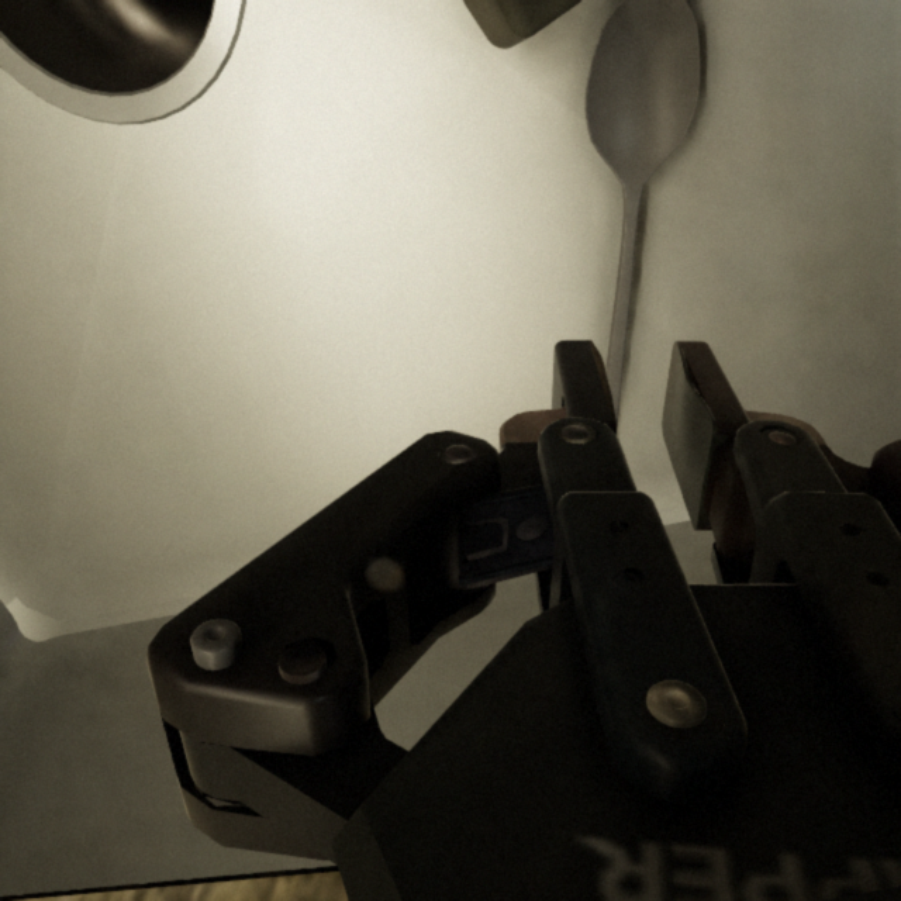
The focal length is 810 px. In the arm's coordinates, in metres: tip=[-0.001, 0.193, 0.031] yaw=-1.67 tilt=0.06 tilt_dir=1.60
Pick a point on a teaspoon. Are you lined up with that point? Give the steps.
Teaspoon: at (631, 76)
Going straight down, the gripper lands at: (601, 234)
Error right in the picture ≈ 0.004 m
Error up in the picture ≈ 0.047 m
Picture right, in the arm's axes = (cos(yaw), sin(yaw)) = (cos(-1.67), sin(-1.67)) = (-0.099, -0.995)
Picture up, in the arm's axes = (-sin(yaw), cos(yaw)) = (0.995, -0.099)
Move = error right × picture right + error up × picture up = 0.004 × (-0.099, -0.995) + 0.047 × (0.995, -0.099) = (0.046, -0.009) m
New position = tip + move = (-0.001, 0.193) + (0.046, -0.009) = (0.045, 0.184) m
Length of the move = √(0.046² + (-0.009)²) = 0.047 m
Lined up (within 0.02 m)? 0.047 ≥ 0.02, so no
